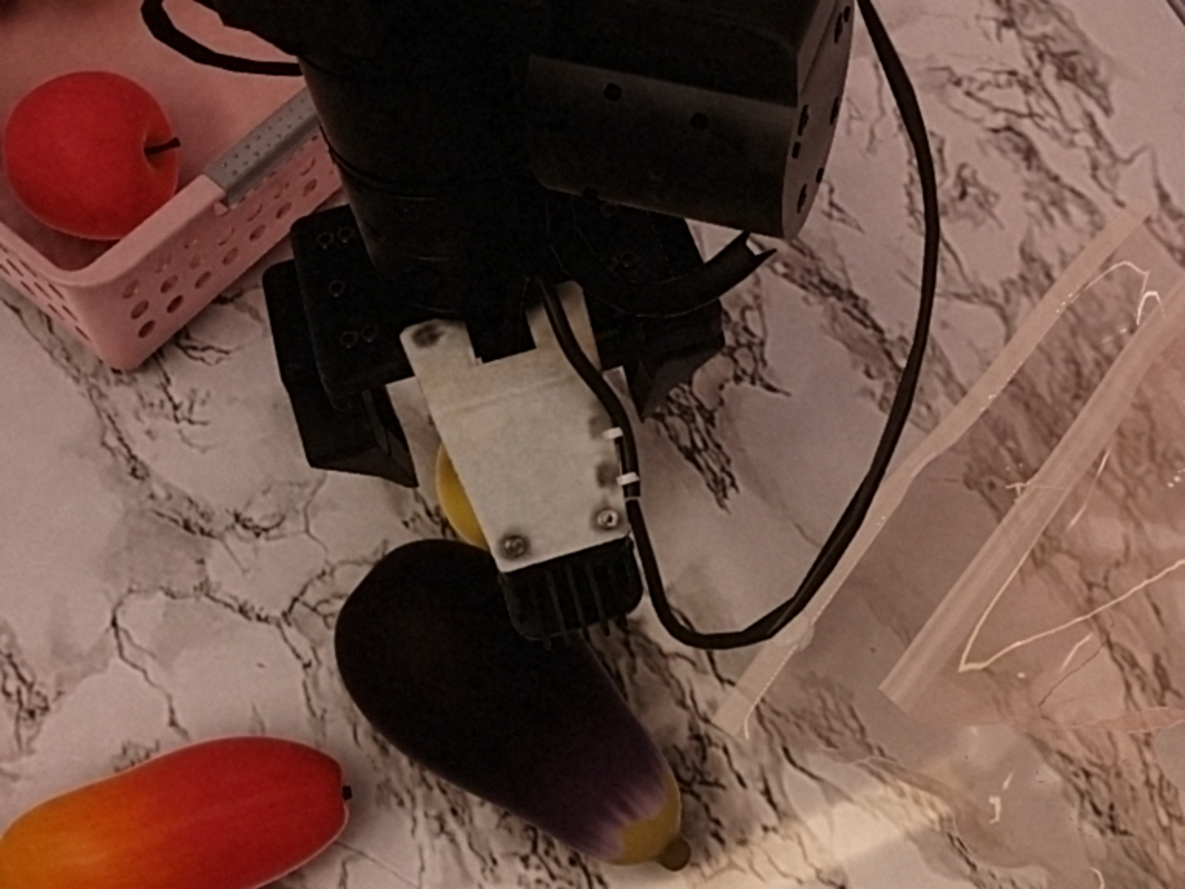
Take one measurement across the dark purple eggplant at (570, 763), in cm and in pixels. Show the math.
Real span ≈ 14.5 cm
Endpoints: (363, 578), (685, 866)
Span in pixels = sqrt((685 - 363)^2 + (866 - 578)^2) = 432 px
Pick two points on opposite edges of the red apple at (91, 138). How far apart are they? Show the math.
Real span ≈ 6.3 cm
Endpoints: (91, 70), (91, 239)
Span in pixels = 239 - 70 = 169 px
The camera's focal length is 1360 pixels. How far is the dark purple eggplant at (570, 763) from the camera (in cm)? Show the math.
Depth = focal length * real span / span in pixels = 1360 * 14.5 / 432 = 45.6 cm
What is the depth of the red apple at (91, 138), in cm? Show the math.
Depth = focal length * real span / span in pixels = 1360 * 6.3 / 169 = 50.7 cm
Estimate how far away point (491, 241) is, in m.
0.345
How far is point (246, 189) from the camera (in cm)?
48.5
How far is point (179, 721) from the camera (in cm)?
48.1
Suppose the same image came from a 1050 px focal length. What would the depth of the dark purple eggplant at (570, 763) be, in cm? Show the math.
Depth = focal length * real span / span in pixels = 1050 * 14.5 / 432 = 35.2 cm
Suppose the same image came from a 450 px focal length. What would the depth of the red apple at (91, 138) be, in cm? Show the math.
Depth = focal length * real span / span in pixels = 450 * 6.3 / 169 = 16.8 cm
